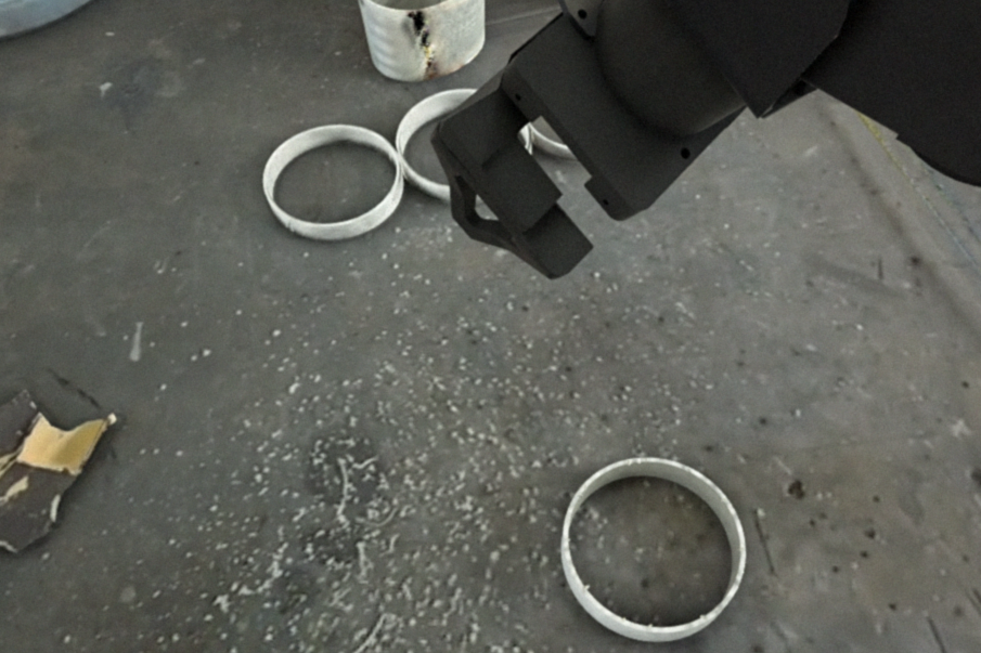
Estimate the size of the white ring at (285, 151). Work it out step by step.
Actual size ≈ 7.6 cm
Edge pixels: (263, 181), (403, 181)
Size in the image = 403 − 263 = 140 px
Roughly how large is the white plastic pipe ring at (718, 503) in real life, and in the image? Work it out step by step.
Actual size ≈ 7.5 cm
Edge pixels: (585, 482), (718, 614)
Size in the image = √((718 − 585)² + (614 − 482)²) = 187 px
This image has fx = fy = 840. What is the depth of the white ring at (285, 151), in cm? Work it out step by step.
Distance = focal length × actual size ÷ size in the image = 840 × 7.6 ÷ 140 = 45.6 cm
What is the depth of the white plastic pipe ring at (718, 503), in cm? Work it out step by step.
Distance = focal length × actual size ÷ size in the image = 840 × 7.5 ÷ 187 = 33.7 cm
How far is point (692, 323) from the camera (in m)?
0.424
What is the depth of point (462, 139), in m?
0.275
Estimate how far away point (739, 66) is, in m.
0.224
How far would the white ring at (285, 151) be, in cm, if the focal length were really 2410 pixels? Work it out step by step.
Distance = focal length × actual size ÷ size in the image = 2410 × 7.6 ÷ 140 = 130.8 cm
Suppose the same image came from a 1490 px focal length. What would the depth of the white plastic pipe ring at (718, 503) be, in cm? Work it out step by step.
Distance = focal length × actual size ÷ size in the image = 1490 × 7.5 ÷ 187 = 59.8 cm
